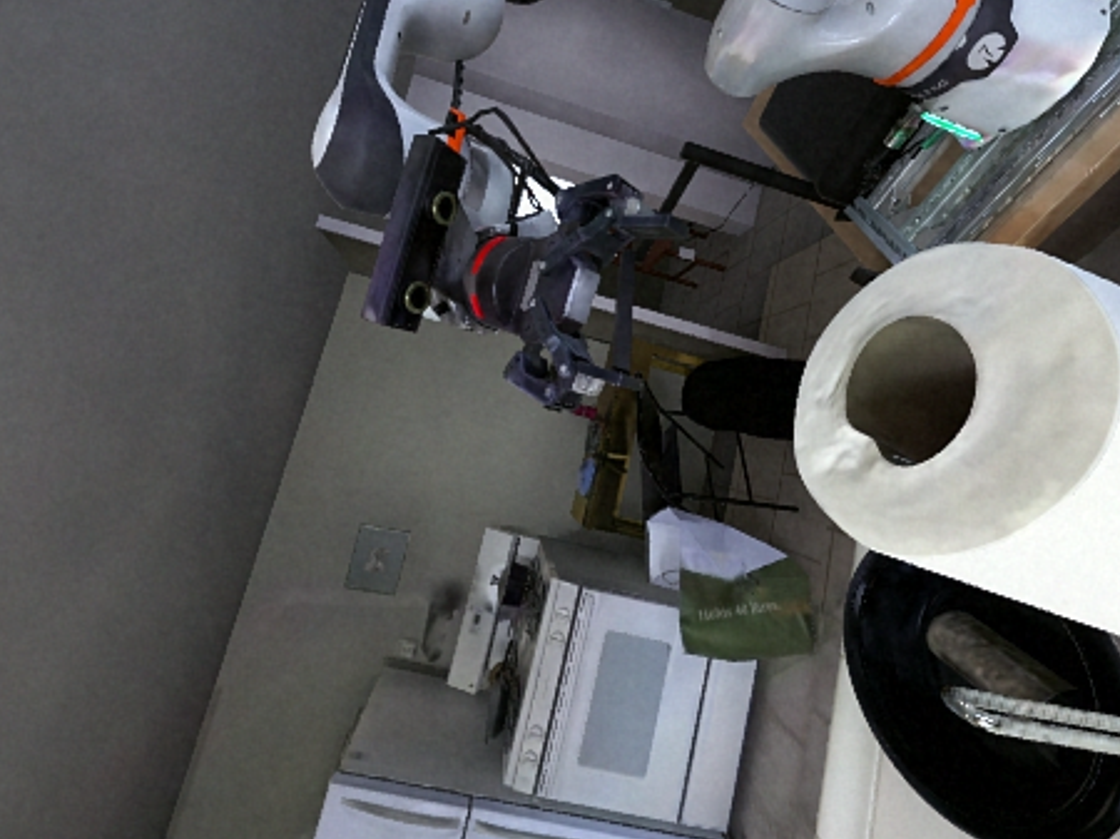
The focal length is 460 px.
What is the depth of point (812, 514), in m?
1.785
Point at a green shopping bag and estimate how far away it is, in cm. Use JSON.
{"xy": [715, 588], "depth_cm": 168.3}
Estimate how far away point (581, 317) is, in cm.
31.0
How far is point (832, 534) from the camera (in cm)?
166.8
